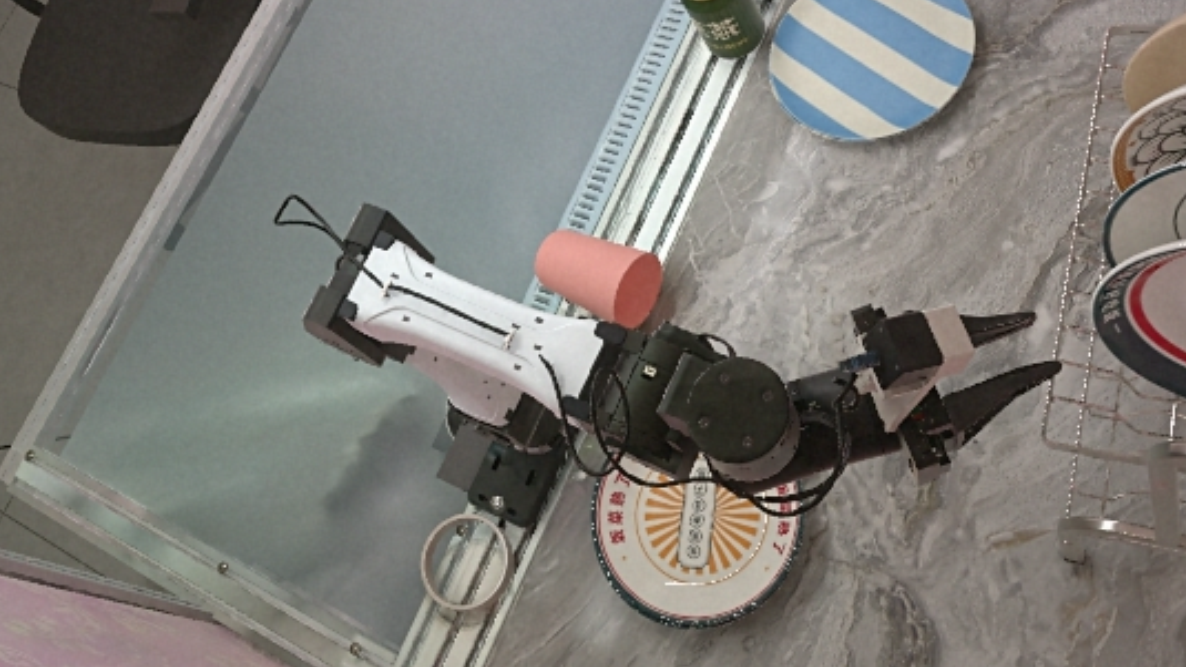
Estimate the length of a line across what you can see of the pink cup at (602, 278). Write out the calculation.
Actual size ≈ 12.6 cm
Edge pixels: (536, 259), (658, 295)
Size in pixels = √((658 - 536)² + (295 - 259)²) = 127 px
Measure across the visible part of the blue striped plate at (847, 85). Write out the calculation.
Actual size ≈ 20.2 cm
Edge pixels: (772, 50), (975, 50)
Size in pixels = 975 - 772 = 203 px
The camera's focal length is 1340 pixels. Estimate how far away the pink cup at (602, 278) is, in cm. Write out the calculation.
Distance = focal length · actual size / size in pixels = 1340 · 12.6 / 127 = 132.9 cm
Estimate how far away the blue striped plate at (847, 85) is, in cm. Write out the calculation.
Distance = focal length · actual size / size in pixels = 1340 · 20.2 / 203 = 133.3 cm
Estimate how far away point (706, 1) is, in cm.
132.9
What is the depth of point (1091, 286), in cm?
117.5
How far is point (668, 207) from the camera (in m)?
1.381
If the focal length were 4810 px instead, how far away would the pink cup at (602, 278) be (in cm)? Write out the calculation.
Distance = focal length · actual size / size in pixels = 4810 · 12.6 / 127 = 477.2 cm
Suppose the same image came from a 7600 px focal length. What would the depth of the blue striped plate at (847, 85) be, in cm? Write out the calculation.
Distance = focal length · actual size / size in pixels = 7600 · 20.2 / 203 = 756.3 cm
